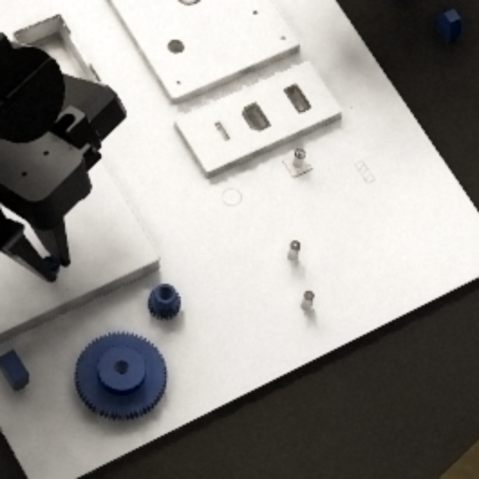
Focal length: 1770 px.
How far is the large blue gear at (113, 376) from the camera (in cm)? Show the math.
Actual span ~ 6.2 cm
Edges: (76, 384), (165, 367)
Span in the image = sqrt((165 - 76)**2 + (384 - 367)**2) = 91 px
Distance = focal length * actual span / span in the image = 1770 * 6.2 / 91 = 120.6 cm
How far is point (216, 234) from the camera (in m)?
1.274
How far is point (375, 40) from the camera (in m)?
1.373
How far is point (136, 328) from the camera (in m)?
1.233
